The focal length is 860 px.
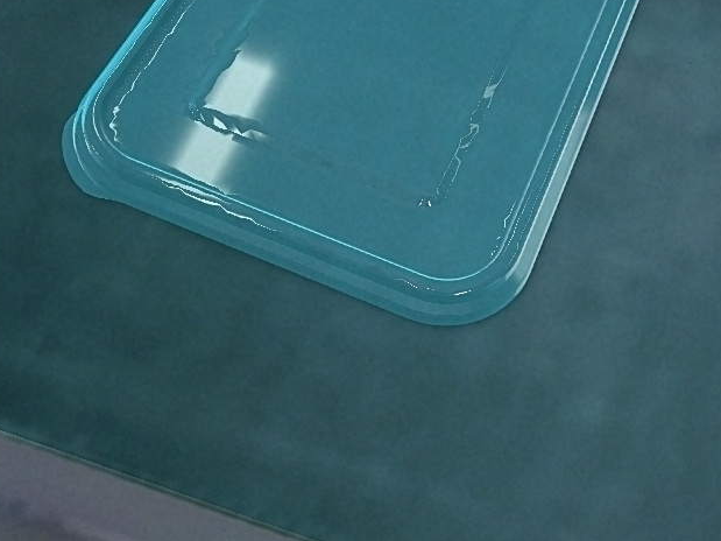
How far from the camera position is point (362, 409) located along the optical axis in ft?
0.614

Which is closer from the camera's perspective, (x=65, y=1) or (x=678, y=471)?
(x=678, y=471)

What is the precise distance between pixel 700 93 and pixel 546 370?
94mm

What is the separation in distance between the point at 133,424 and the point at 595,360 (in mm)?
103

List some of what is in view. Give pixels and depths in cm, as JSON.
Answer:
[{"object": "lid", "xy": [432, 168], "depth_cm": 20.7}]

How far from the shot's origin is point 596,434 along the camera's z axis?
0.606ft

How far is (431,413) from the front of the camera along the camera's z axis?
0.613ft

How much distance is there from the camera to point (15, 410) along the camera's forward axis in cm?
18.7

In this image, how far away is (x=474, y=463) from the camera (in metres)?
0.182

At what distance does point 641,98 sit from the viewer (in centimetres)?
22.7

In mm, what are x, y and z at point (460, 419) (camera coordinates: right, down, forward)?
(22, 33, 186)

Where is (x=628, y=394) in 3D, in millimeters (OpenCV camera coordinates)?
(60, 28, 189)

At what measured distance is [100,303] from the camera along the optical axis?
0.651 feet

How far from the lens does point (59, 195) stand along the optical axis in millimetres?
211

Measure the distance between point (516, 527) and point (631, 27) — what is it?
14.4 cm

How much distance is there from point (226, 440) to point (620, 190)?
0.114m

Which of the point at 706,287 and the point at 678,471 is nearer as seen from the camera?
the point at 678,471

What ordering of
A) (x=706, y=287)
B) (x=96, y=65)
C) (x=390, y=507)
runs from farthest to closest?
(x=96, y=65)
(x=706, y=287)
(x=390, y=507)
